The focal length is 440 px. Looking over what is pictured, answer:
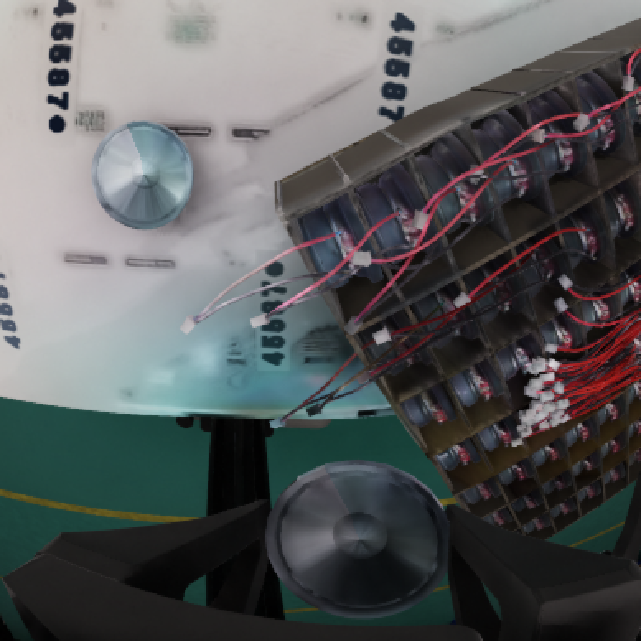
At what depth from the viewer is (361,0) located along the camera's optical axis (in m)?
0.182

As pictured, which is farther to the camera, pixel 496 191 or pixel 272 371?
pixel 272 371

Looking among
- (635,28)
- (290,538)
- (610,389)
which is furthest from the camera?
(610,389)

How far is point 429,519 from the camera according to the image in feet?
0.391

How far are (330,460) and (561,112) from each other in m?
1.388

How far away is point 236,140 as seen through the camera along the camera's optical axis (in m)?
0.216

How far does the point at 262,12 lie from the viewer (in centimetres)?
18.2

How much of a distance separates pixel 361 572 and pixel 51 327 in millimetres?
245

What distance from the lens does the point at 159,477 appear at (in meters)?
1.404

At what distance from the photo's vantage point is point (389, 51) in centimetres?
19.8

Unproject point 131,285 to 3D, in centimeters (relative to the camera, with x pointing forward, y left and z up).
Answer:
(25.3, 11.6, 1.6)

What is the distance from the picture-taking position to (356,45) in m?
0.195

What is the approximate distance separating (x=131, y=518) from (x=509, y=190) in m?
1.800

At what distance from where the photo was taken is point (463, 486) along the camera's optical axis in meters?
0.307

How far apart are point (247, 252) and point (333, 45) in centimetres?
12.5

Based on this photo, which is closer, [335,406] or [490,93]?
[490,93]

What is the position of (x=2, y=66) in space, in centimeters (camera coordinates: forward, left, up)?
(17.5, 19.0, 12.6)

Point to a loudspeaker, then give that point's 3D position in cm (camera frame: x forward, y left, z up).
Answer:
(567, 152), at (18.3, -12.4, 8.1)
